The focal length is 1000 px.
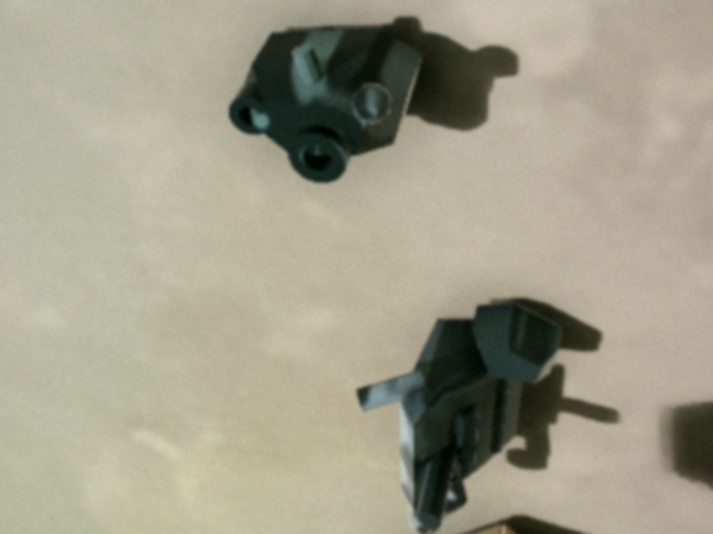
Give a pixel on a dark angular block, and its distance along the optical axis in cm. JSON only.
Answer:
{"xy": [443, 389], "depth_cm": 11.6}

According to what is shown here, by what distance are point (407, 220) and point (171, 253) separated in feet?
0.11

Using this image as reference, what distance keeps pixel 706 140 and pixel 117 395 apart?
3.82 inches

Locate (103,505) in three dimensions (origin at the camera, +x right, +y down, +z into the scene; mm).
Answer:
(-46, 43, 180)

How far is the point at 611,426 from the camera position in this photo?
133mm

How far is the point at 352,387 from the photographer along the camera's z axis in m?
0.14

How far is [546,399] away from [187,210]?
0.174 feet

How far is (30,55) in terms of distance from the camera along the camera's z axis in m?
0.12

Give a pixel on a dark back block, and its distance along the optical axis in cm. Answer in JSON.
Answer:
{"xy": [368, 90], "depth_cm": 9.2}

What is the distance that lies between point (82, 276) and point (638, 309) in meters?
0.07

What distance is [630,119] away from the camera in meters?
0.10

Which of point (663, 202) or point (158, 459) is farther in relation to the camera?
point (158, 459)

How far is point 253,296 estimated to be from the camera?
0.13 m

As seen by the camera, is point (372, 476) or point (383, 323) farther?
point (372, 476)

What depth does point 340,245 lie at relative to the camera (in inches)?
4.86

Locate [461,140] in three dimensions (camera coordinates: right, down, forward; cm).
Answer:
(1.1, -1.4, 10.9)

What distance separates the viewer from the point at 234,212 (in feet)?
0.41

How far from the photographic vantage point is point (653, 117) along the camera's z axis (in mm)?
101

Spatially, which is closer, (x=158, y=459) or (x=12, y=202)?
(x=12, y=202)
